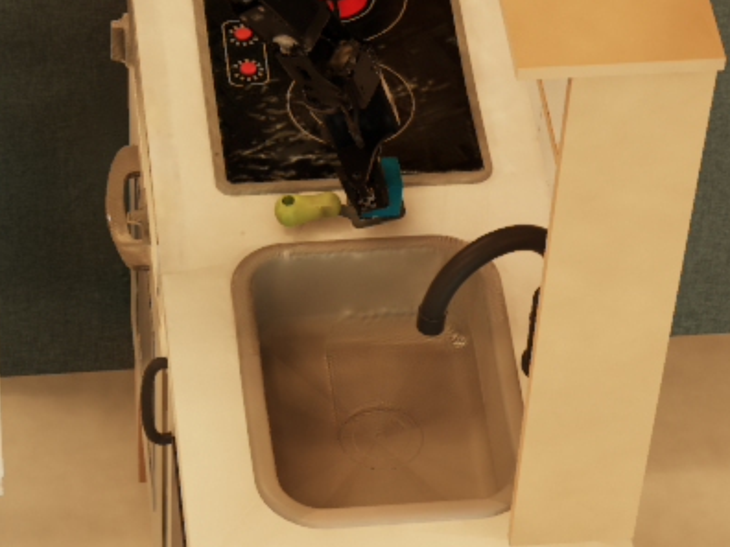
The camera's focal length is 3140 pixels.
Q: Let me know the depth of the green toy at x=286, y=216.
A. 1.32m B. 3.50m C. 2.15m
A: C
Q: Please tell me the depth of pixel x=301, y=185 as seen from the camera.
A. 4.59m B. 2.19m C. 1.04m
A: B
Q: Give the depth of pixel x=376, y=41 relative to the camera.
A. 4.47m B. 2.29m C. 8.73m
A: B
